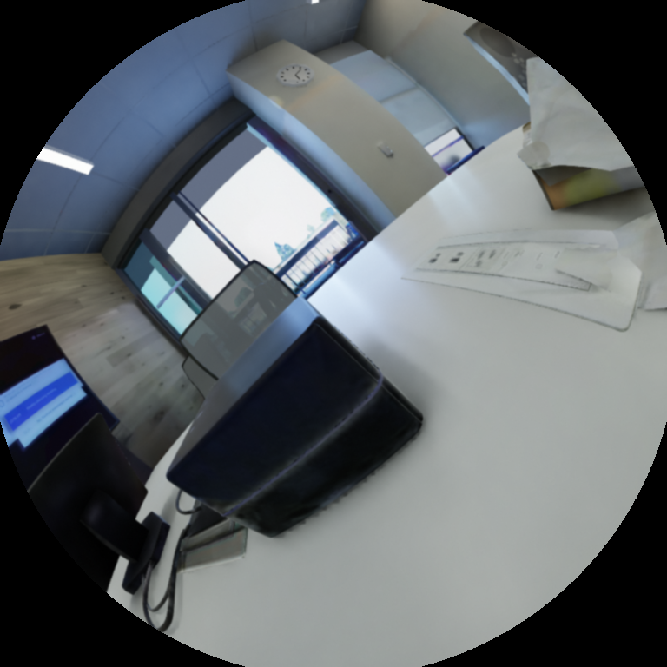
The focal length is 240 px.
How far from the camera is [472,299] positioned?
0.135 m

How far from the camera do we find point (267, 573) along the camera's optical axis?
0.253ft

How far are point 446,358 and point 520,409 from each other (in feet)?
0.182

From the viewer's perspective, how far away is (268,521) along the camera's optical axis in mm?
94

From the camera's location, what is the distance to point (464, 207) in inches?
10.92

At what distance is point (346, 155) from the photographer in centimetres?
148.0

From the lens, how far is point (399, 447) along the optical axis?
96 millimetres

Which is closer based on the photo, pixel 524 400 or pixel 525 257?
pixel 524 400

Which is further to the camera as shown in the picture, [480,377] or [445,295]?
[445,295]

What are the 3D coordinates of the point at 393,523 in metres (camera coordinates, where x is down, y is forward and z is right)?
(0.073, 0.069, 0.023)

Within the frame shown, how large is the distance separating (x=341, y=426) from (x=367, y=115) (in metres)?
2.281

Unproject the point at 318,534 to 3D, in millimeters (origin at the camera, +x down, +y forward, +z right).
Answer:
(97, 86, -7)

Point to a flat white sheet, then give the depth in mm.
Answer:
(588,268), 65 mm

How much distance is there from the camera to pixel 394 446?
0.096 m

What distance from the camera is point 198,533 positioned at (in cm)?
13.9

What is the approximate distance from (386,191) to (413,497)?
1964 millimetres

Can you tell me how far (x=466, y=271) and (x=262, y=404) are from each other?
0.552 feet

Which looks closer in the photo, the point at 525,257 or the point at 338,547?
the point at 338,547
